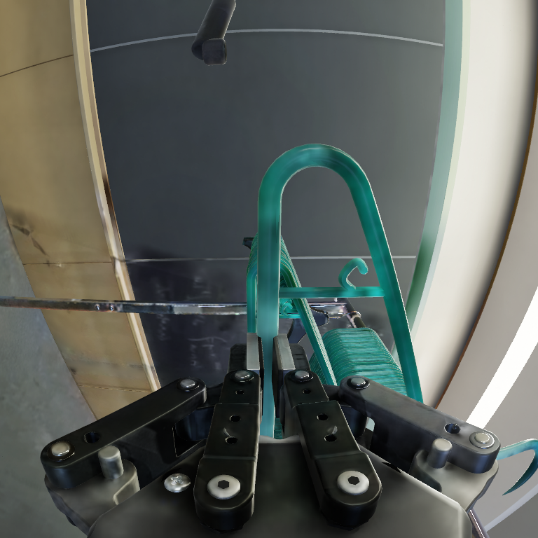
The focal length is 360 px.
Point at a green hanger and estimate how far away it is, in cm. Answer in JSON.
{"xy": [362, 188], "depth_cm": 13.7}
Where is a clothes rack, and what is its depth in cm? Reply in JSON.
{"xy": [171, 308], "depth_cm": 82.2}
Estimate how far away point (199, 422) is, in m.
0.108
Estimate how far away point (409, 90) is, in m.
1.270
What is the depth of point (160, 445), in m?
0.095
